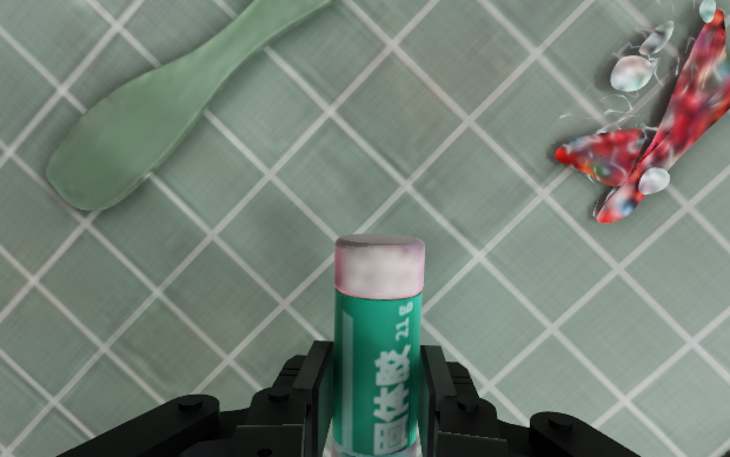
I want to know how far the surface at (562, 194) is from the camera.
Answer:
0.214 meters
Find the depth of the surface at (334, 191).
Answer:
0.219 meters
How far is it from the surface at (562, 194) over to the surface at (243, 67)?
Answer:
0.150 meters
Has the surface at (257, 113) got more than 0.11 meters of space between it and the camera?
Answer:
yes
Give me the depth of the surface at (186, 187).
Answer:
0.222 meters
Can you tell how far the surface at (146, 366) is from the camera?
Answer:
0.234 meters
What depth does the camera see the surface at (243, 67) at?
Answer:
0.215 meters
